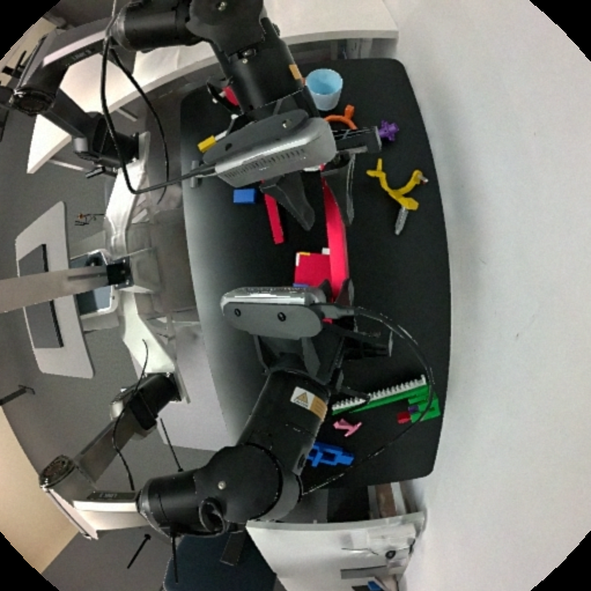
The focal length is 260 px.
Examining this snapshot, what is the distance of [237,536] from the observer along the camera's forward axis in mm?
806

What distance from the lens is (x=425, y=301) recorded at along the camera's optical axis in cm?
52.4

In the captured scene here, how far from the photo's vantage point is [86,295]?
585 millimetres

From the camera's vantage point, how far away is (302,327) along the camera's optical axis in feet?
0.57

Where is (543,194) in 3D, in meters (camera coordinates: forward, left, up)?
(0.192, -0.294, 0.120)

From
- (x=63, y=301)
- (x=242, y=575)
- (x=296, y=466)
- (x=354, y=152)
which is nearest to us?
(x=296, y=466)

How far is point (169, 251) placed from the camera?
80.0cm

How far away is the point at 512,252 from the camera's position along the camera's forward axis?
279mm

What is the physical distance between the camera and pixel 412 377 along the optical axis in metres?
0.55

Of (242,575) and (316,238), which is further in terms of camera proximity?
(242,575)

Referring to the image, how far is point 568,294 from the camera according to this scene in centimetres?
17.4

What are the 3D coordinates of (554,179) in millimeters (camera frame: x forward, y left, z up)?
(165, -289, 129)

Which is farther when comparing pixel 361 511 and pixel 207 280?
pixel 361 511

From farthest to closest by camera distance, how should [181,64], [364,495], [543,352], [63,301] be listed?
[364,495]
[63,301]
[181,64]
[543,352]

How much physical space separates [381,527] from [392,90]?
4.059 feet

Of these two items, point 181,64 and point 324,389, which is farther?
point 181,64

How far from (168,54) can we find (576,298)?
99.4cm

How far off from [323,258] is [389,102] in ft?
1.35

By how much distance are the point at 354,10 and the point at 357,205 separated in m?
0.57

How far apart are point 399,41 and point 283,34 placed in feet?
0.98

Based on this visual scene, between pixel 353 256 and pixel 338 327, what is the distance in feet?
1.10

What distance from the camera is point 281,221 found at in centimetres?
53.9

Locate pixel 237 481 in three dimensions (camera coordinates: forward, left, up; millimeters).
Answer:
(138, 38, -123)
